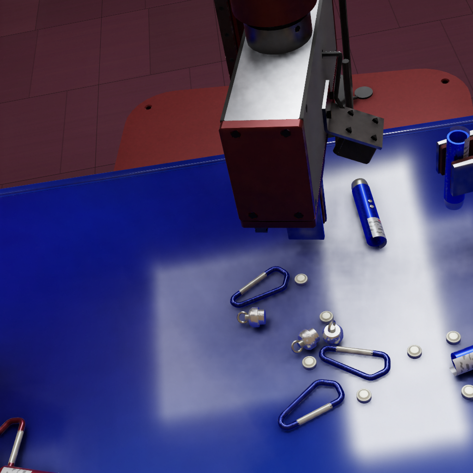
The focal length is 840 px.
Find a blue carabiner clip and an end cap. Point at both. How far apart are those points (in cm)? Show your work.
Blue carabiner clip: pixel (293, 406), depth ≈ 50.5 cm
End cap: pixel (335, 331), depth ≈ 52.9 cm
Gap in the image plane ≈ 5.1 cm
Depth gap = 52.9 − 50.5 = 2.4 cm
Distance = √(gap in the image plane² + depth gap²) = √(5.1² + 2.4²) = 5.6 cm
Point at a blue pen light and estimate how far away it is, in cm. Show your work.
Pixel: (360, 188)
Opposite edges: (359, 216), (377, 211)
Size in the image = √((377 − 359)² + (216 − 211)²) = 19 px
Real size ≈ 1.3 cm
Depth = focal length × real size / size in the image = 840 × 1.3 / 19 = 57.5 cm
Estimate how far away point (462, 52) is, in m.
1.88
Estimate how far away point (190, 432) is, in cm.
50.8
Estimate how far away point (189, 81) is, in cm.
197.6
